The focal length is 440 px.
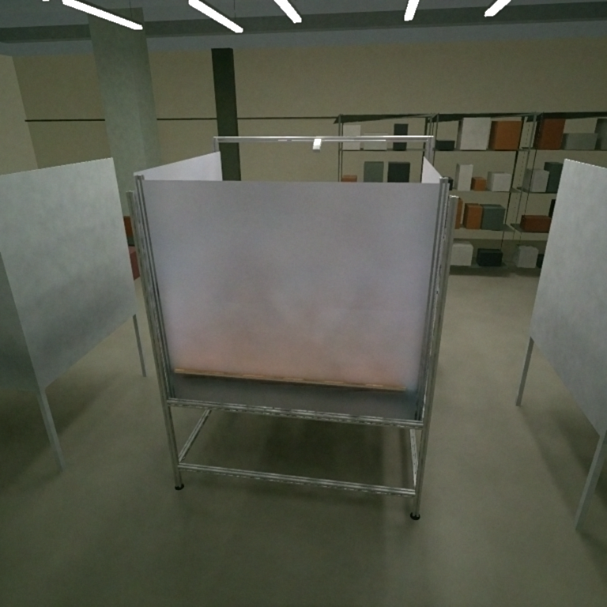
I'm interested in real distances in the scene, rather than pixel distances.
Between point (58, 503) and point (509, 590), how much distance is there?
7.413 feet

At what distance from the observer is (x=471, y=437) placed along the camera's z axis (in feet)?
9.280

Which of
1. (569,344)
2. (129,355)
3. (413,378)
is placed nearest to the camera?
(413,378)

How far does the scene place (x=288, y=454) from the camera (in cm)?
270.6

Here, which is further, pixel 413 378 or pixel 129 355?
pixel 129 355

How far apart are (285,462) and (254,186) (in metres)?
1.665

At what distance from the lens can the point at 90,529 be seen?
2.225 metres

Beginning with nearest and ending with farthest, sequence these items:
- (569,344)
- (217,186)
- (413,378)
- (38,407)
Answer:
(217,186) < (413,378) < (569,344) < (38,407)

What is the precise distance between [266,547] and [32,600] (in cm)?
101.3

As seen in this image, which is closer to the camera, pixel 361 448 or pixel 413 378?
pixel 413 378

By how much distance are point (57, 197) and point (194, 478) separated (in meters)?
1.732

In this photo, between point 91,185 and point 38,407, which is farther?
point 38,407

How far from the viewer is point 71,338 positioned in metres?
2.588

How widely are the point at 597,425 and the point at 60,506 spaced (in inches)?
106.44

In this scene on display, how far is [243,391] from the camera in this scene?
2169 millimetres

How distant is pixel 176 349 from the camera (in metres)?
2.136

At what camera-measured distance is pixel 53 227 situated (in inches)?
94.29

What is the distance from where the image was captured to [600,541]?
84.05 inches

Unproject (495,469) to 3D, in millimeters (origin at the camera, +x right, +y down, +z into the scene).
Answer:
(1117, 961, 2574)

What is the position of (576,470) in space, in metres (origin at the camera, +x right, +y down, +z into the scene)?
(1.574, 0.964, 2.557)

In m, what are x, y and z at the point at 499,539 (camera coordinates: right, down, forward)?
(0.951, 1.143, 2.148)

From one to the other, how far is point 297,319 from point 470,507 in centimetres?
139.1

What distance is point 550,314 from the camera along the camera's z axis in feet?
8.526
